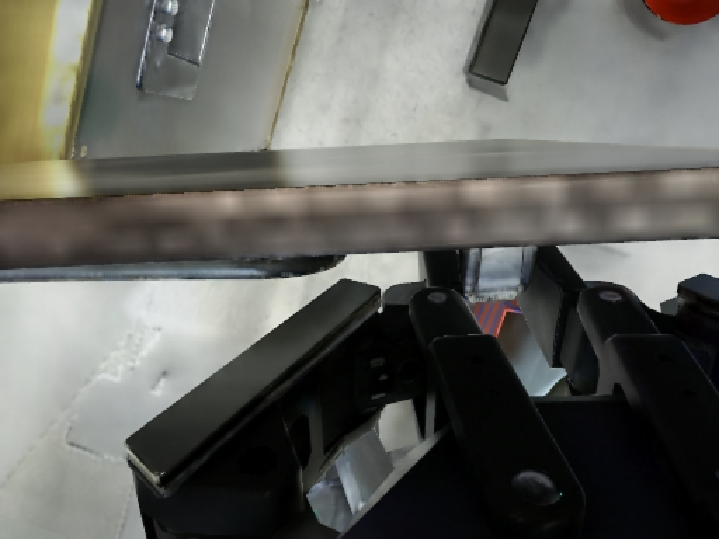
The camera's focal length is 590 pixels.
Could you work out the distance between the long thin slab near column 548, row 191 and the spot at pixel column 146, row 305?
113.3 cm
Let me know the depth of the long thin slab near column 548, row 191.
7.3 cm
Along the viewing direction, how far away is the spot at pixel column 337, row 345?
11.1 cm
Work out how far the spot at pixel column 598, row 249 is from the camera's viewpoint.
107.9 cm
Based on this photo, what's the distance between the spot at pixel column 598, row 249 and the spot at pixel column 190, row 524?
110.2 cm
